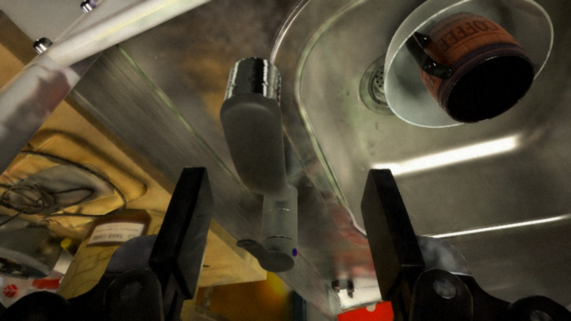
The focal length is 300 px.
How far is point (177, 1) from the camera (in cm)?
15.6
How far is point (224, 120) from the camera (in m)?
0.114
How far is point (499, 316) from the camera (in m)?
0.068
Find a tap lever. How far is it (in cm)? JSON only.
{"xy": [281, 262], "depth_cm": 31.1}
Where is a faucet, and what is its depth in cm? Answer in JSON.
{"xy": [254, 160], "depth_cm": 13.4}
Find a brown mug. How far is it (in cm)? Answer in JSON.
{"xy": [467, 76], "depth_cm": 39.3}
